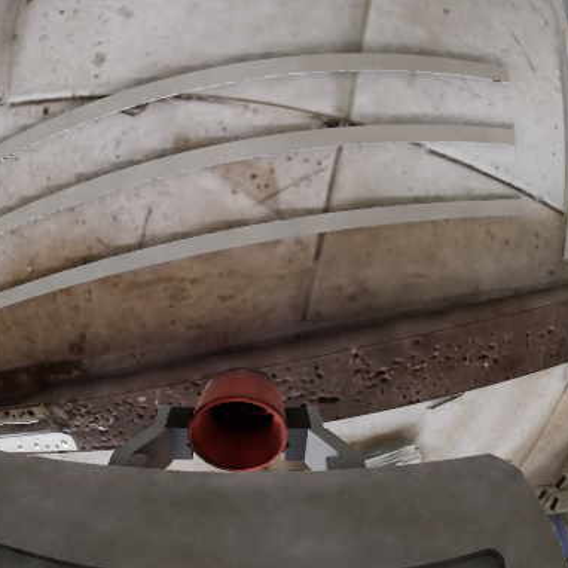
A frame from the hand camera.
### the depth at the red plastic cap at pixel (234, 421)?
15.3cm

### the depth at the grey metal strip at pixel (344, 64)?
19.1cm

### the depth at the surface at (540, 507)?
7.4cm

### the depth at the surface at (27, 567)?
5.1cm

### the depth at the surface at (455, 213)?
22.3cm

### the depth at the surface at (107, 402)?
20.7cm

